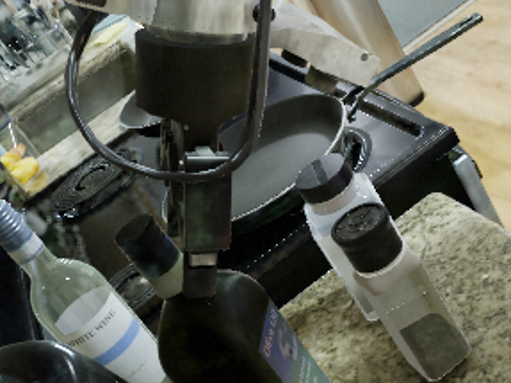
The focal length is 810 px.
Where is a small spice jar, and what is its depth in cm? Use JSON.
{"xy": [437, 353], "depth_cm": 72.3}
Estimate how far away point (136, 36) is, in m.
0.50
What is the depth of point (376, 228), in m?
0.66
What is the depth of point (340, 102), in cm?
104.8
